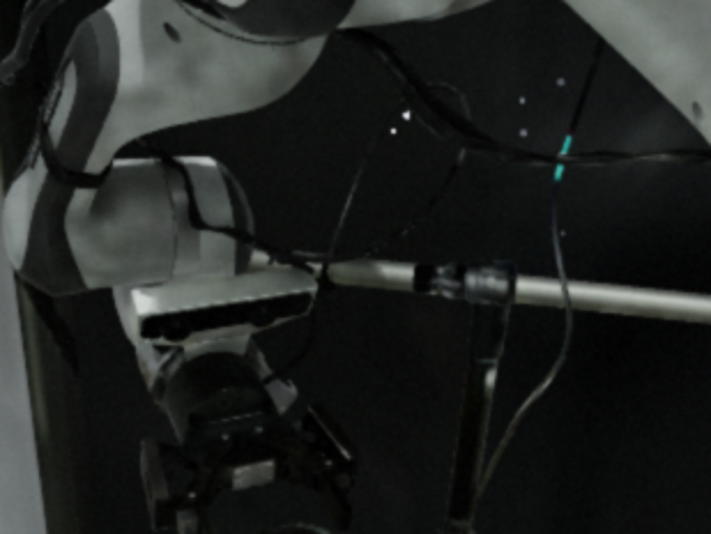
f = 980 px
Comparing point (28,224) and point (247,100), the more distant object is point (28,224).
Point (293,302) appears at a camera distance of 72.8 cm.
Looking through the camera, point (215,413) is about 71.0 cm away.
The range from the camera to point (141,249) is 73.9 cm.
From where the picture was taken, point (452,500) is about 68.0 cm away.
